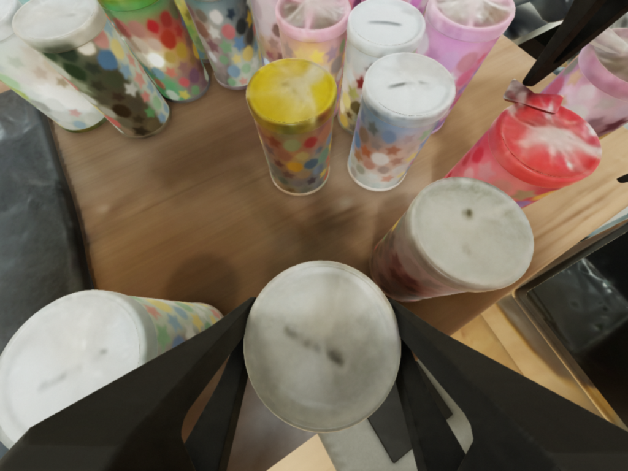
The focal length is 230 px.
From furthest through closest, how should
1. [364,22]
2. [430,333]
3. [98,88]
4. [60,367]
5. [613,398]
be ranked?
1. [613,398]
2. [98,88]
3. [364,22]
4. [60,367]
5. [430,333]

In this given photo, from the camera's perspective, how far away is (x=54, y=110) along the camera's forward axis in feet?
0.777

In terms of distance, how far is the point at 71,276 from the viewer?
0.652ft

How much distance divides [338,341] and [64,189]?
30.2 centimetres

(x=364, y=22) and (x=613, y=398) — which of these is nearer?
(x=364, y=22)

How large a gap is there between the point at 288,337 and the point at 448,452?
0.064 m

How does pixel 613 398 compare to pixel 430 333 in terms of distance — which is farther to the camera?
pixel 613 398

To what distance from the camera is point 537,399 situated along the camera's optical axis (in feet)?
0.157

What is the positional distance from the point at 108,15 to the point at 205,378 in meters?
0.305

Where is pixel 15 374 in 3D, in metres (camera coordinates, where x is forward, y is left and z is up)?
(0.097, 0.124, -0.058)

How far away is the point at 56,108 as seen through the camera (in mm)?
235

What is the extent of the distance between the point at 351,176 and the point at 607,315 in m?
1.313

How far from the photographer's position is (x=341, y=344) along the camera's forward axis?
9.1cm

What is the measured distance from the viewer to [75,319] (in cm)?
10.4

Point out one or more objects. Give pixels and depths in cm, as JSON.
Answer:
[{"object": "white lidded jar", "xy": [110, 83], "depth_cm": 20.5}, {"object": "yellow lidded jar", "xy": [287, 154], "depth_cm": 17.8}]

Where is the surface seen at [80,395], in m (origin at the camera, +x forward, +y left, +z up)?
(0.094, 0.093, -0.064)

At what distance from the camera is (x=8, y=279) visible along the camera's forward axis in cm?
19.7

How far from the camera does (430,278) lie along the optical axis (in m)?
0.125
